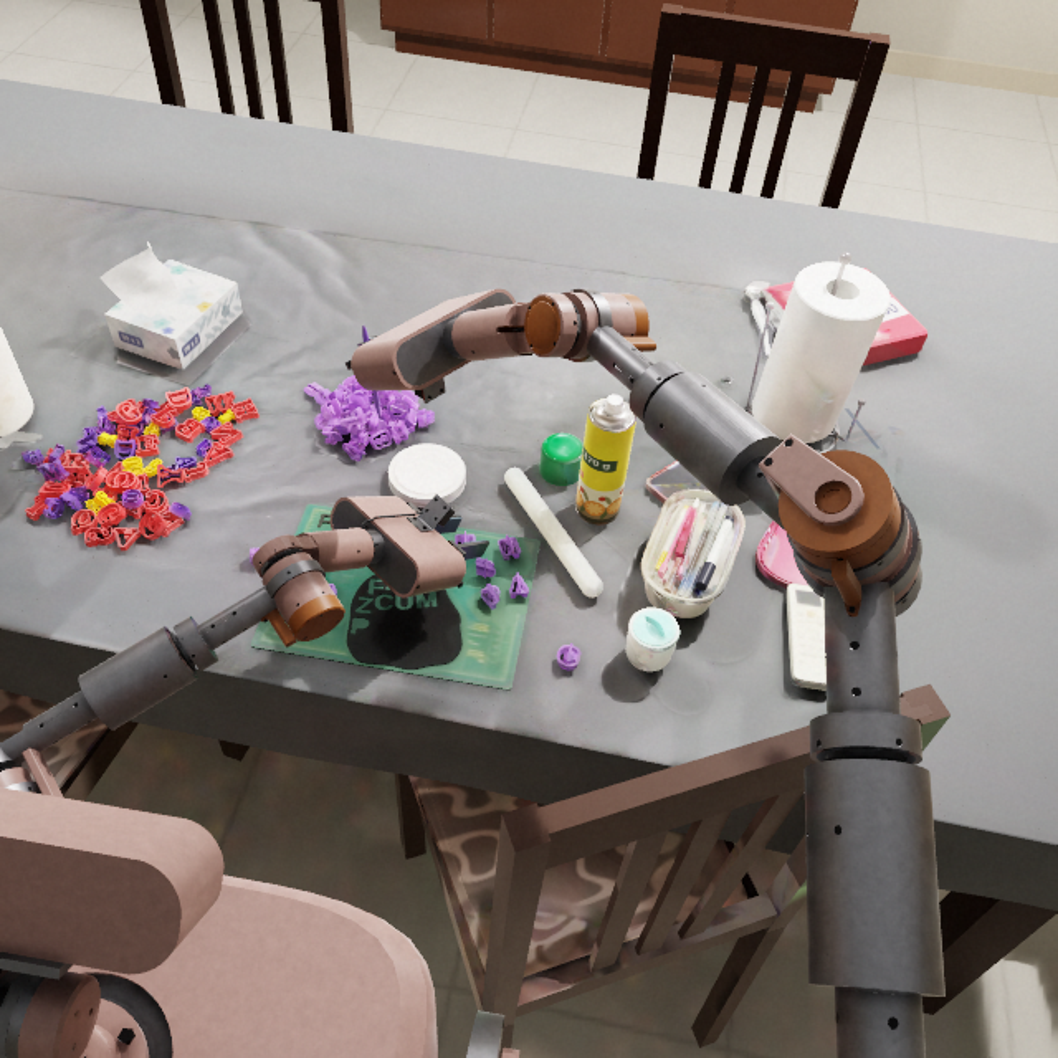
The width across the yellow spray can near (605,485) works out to 0.2 ft.
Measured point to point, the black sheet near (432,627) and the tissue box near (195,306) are 2.1 ft apart.
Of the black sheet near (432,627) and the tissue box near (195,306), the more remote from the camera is the tissue box.
